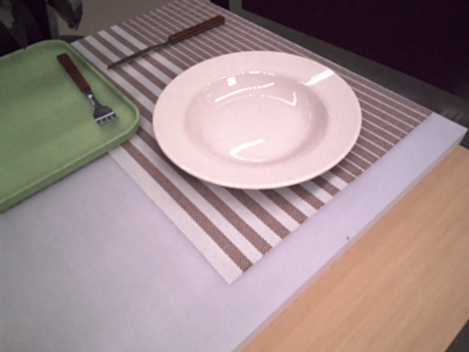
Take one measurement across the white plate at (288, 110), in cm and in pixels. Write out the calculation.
Real size ≈ 21.0 cm
Edges: (152, 120), (361, 120)
Size in the image = 361 − 152 = 209 px
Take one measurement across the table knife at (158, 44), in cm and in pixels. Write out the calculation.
Real size ≈ 19.4 cm
Edges: (107, 66), (224, 18)
Size in the image = √((224 − 107)² + (66 − 18)²) = 126 px
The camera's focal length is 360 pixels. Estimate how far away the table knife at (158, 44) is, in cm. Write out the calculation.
Distance = focal length × real size / size in the image = 360 × 19.4 / 126 = 55.4 cm
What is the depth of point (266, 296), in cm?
28.5
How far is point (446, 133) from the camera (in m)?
0.391
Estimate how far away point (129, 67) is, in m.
0.500
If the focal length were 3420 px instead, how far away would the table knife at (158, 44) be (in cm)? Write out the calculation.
Distance = focal length × real size / size in the image = 3420 × 19.4 / 126 = 526.6 cm
